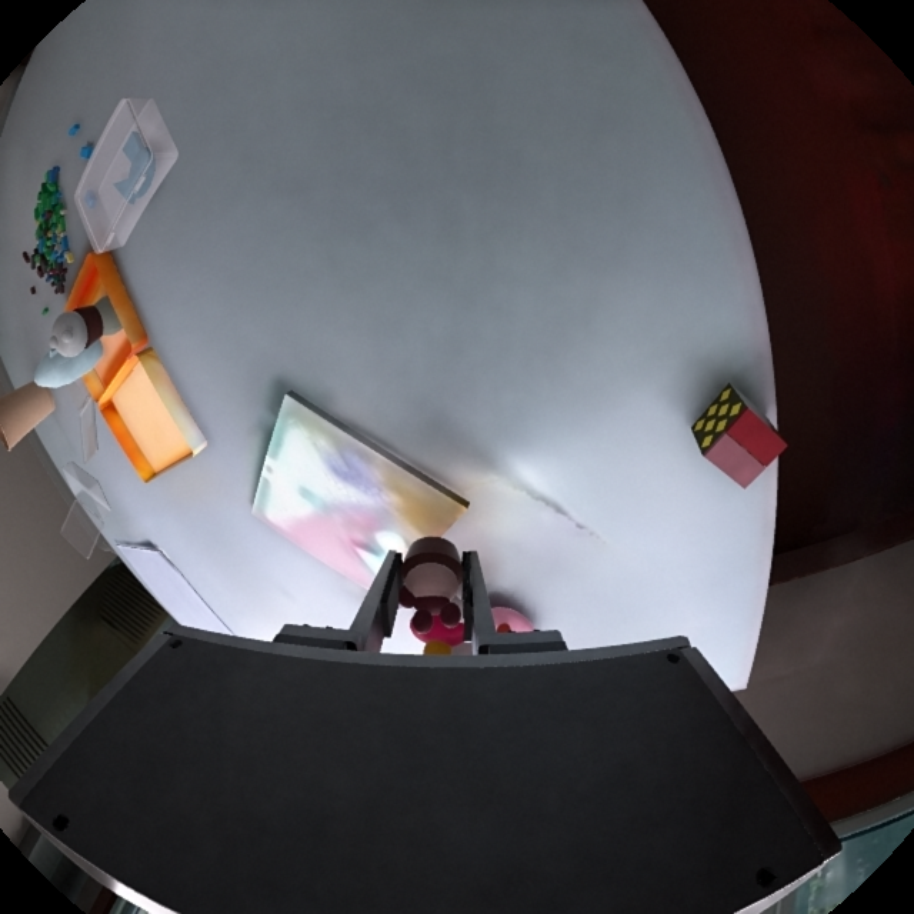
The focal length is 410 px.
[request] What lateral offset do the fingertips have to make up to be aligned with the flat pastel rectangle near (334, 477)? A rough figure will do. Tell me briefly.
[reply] Best guess: 6 cm to the left.
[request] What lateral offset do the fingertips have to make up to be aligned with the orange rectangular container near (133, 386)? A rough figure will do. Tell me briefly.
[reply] Best guess: 27 cm to the left.
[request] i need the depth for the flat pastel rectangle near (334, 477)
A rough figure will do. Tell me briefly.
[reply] 25 cm.
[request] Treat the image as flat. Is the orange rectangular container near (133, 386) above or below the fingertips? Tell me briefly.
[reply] The orange rectangular container near (133, 386) appears above the fingertips in the image.
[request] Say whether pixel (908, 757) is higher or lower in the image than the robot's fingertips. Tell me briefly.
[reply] Pixel (908, 757) is lower in the image.
